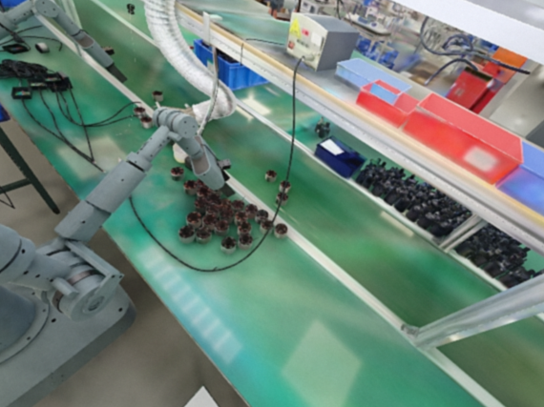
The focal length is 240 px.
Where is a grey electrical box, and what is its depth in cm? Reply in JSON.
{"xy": [313, 40], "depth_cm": 57.1}
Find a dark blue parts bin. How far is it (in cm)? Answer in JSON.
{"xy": [345, 172], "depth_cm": 115.3}
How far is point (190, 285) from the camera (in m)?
0.67
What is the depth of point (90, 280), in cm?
39.2
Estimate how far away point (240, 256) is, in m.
0.76
